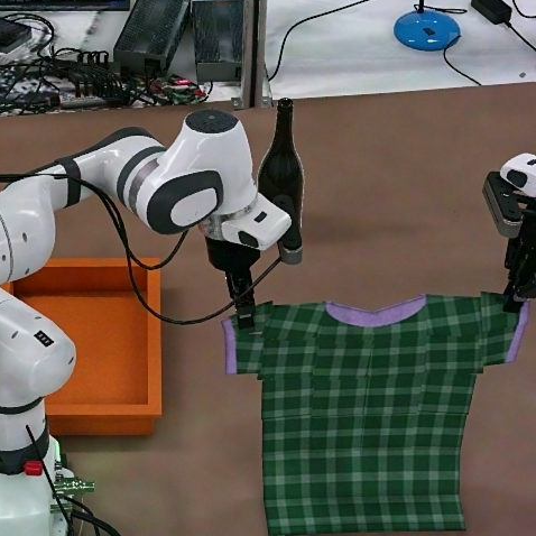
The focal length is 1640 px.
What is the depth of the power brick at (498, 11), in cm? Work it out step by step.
Actual size ≈ 7.7 cm
Opposite edges: (477, 11), (512, 11)
Apparent size = 512 - 477 = 35 px
Depth = focal length × actual size / apparent size = 1640 × 7.7 / 35 = 360.8 cm
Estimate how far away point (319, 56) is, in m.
3.519
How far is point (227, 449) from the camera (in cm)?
268.1
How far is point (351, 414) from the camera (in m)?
2.537
